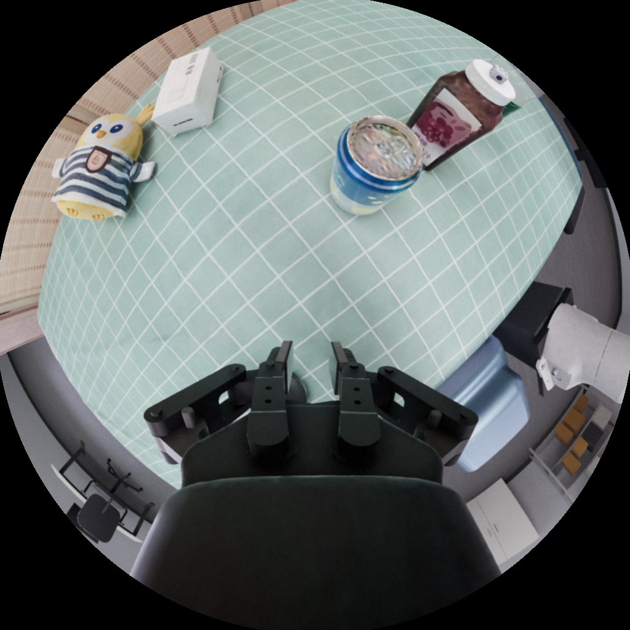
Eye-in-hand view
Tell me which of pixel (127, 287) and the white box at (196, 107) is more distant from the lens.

Pixel (127, 287)

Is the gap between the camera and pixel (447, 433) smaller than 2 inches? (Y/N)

N

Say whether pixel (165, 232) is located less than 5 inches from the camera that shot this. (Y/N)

N

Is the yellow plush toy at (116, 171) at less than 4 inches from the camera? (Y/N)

N

